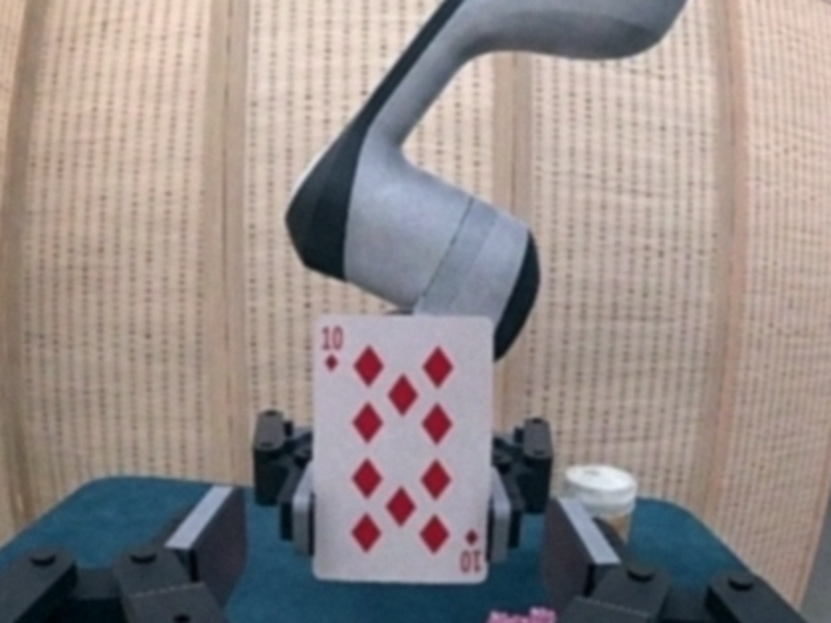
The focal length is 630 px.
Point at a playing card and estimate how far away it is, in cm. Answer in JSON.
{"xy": [396, 428], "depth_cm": 20.0}
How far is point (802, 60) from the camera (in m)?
1.140
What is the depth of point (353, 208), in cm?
39.5
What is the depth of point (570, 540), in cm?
12.3
